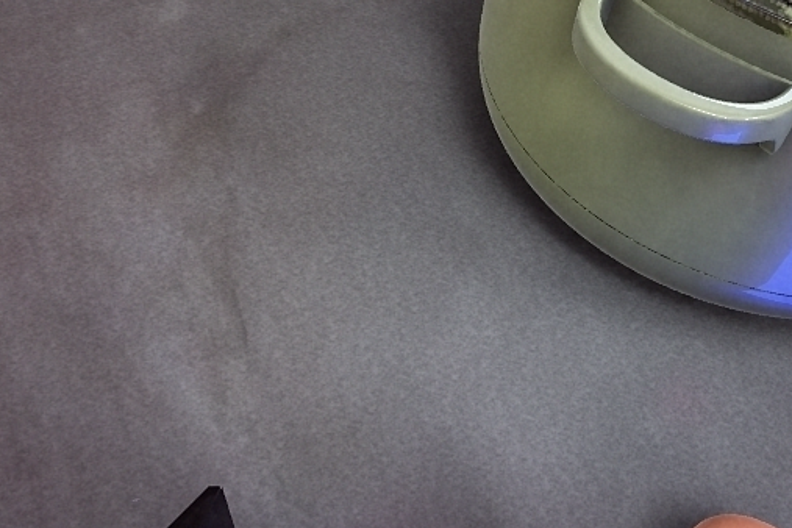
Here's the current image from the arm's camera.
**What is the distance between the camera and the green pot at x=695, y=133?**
about 25.8 centimetres

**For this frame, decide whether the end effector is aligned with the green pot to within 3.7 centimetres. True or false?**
false

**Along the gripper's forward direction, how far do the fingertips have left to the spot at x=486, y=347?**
about 18.4 centimetres

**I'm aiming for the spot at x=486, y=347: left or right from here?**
left

